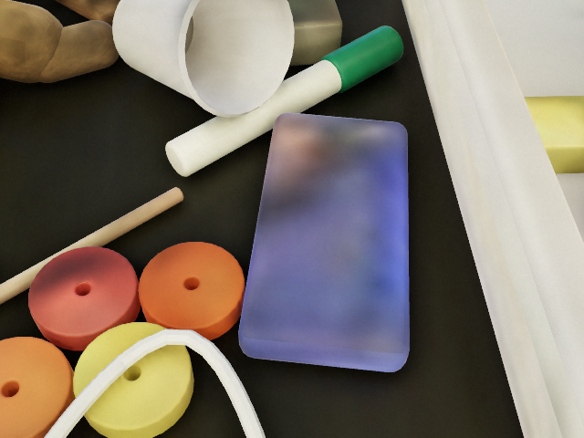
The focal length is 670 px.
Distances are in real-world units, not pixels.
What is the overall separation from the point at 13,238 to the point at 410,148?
16.3cm

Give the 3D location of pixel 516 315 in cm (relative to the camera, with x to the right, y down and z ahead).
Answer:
(6.4, 2.7, 19.0)

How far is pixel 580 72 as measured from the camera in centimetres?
31.5

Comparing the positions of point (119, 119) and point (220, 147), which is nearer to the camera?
point (220, 147)

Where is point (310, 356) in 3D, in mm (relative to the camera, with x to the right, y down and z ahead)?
(6, 44, 213)

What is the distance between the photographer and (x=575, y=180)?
272 mm

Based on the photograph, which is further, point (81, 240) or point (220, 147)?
point (220, 147)

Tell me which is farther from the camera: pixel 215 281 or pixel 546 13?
pixel 546 13

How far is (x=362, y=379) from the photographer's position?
0.220 m

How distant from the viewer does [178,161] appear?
26.3 cm

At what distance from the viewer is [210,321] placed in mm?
219

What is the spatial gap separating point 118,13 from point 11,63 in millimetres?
50

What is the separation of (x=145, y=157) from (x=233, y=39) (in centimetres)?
6.6

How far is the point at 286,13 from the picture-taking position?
10.58 inches

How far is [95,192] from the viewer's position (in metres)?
0.267

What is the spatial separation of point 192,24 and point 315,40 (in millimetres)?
57

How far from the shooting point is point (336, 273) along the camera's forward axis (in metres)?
0.225

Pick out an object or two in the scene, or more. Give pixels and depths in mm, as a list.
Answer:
- red disc (57,296): 223 mm
- wooden stick (112,229): 248 mm
- green-capped white marker (296,89): 284 mm
